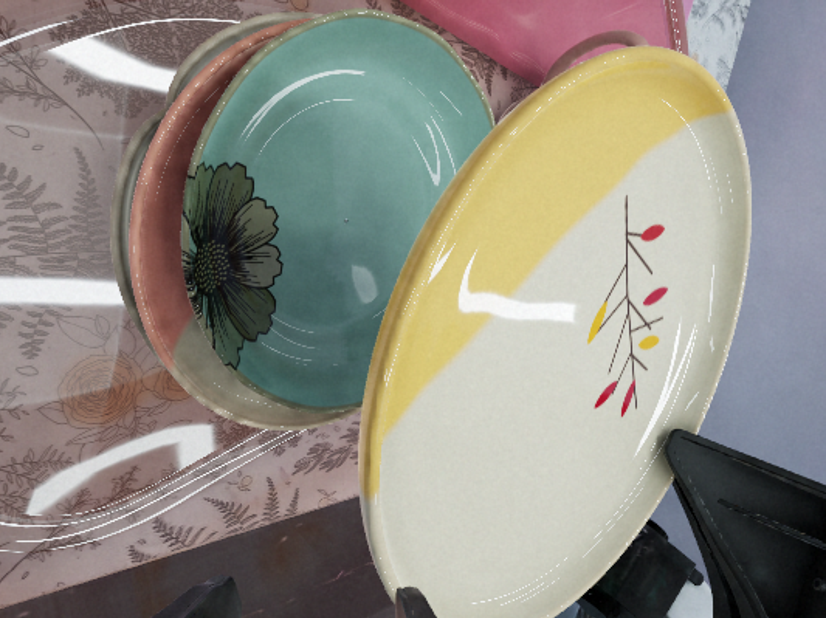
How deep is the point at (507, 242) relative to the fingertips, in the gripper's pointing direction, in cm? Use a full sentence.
Along where the gripper points, the separation between its tips and the point at (507, 242) is 9.2 cm.
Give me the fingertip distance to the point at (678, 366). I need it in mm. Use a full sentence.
Measured from the fingertips, the point at (678, 366) is 221 mm away.
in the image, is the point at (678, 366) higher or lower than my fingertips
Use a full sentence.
In the image, the point at (678, 366) appears higher than the fingertips.
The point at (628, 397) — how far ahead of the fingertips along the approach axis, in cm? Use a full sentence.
Projected onto the approach axis, the distance from the fingertips to the point at (628, 397) comes to 12.5 cm.
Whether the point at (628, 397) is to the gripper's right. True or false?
true
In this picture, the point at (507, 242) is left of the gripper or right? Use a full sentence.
In this image, the point at (507, 242) sits on the gripper's right.
